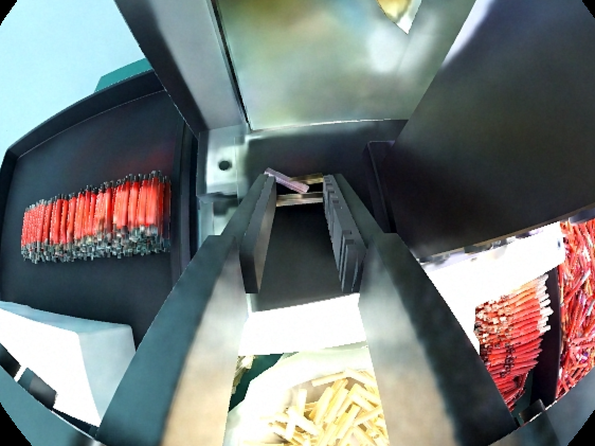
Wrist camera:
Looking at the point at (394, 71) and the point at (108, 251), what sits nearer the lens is the point at (394, 71).
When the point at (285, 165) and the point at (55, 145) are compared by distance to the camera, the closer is the point at (285, 165).
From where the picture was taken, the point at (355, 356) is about twelve centimetres away.
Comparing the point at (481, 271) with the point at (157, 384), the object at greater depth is the point at (481, 271).
